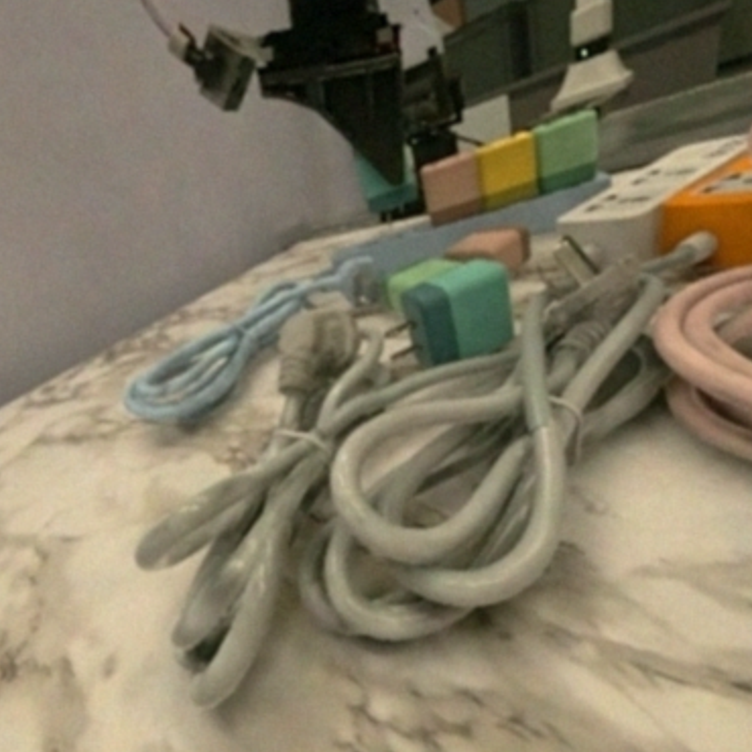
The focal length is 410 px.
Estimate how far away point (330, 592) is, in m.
0.102
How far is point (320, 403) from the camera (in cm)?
22.1
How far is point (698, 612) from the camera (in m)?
0.089
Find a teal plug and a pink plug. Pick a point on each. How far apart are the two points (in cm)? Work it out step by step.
Teal plug: at (379, 200), depth ≈ 34.5 cm
Pink plug: at (444, 179), depth ≈ 32.8 cm
Gap across the image ≈ 5.1 cm
Depth gap = 34.5 - 32.8 = 1.7 cm
Distance = sqrt(gap across the image^2 + depth gap^2) = sqrt(5.1^2 + 1.7^2) = 5.4 cm
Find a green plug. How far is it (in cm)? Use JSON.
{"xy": [572, 145], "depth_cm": 30.3}
